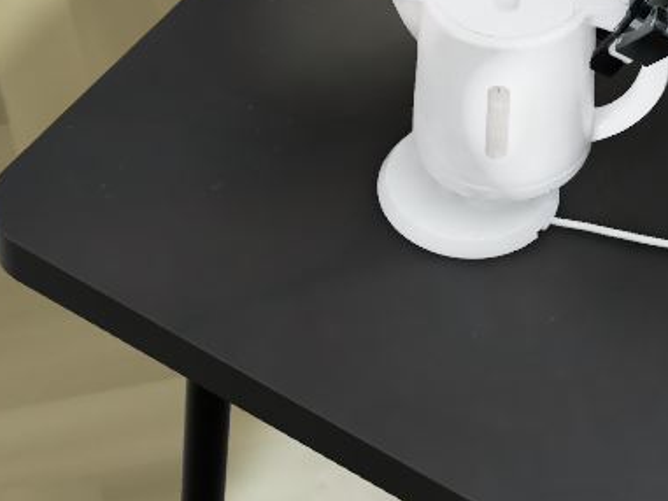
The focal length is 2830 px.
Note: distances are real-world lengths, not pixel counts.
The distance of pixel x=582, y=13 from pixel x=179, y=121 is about 0.4m.
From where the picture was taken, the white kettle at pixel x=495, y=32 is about 1.9m away.
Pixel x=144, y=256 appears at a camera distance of 2.1m.
